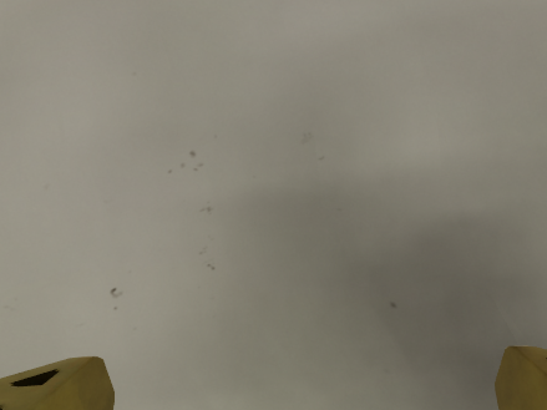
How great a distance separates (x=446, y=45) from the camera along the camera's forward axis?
0.747 feet

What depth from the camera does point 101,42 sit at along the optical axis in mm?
283

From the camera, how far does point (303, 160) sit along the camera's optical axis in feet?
0.71

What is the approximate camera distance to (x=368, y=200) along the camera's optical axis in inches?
7.93

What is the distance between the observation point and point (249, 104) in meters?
0.24

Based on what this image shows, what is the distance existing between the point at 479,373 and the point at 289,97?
0.15m

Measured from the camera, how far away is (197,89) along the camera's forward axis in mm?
252

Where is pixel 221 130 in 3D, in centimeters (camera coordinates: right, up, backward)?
(-2.4, 3.5, -23.7)

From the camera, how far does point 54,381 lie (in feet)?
0.26

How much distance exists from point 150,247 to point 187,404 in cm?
7.2

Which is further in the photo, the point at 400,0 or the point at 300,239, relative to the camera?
the point at 400,0

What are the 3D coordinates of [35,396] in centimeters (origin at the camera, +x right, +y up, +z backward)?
(-3.7, -3.0, -7.4)

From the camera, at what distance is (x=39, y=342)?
0.683ft

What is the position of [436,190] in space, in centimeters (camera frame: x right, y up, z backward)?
(6.9, 0.6, -19.6)

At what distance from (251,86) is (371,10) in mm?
73

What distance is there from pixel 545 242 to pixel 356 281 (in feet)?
0.24

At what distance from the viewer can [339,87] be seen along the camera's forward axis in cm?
23.1

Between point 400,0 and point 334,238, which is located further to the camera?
point 400,0

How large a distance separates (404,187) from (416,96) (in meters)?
0.05

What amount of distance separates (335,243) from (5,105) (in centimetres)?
20.4
